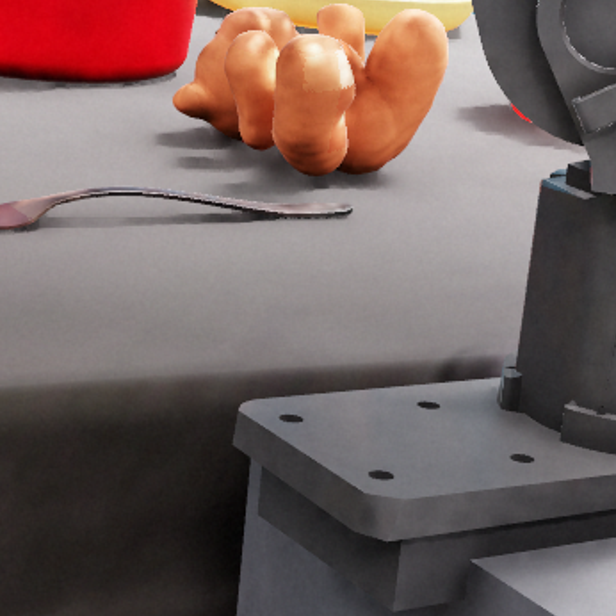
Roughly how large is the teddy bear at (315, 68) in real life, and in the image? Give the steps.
Physical size ≈ 9.6 cm
Opposite edges: (222, 21), (421, 121)
Apparent size = √((421 - 222)² + (121 - 21)²) = 223 px
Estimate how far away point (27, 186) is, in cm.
75.8
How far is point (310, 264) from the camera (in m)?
0.706
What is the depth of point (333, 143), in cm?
81.2
